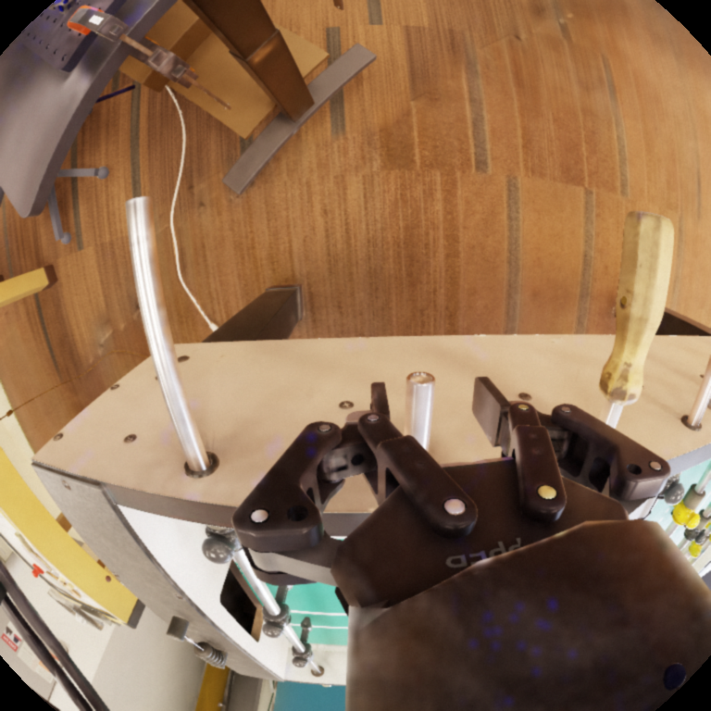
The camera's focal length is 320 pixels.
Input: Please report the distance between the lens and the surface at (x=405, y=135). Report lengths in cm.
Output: It's 78.1 centimetres away.
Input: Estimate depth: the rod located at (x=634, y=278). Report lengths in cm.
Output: 13.6 centimetres, roughly.
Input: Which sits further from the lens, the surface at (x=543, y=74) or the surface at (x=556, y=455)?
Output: Probably the surface at (x=543, y=74).
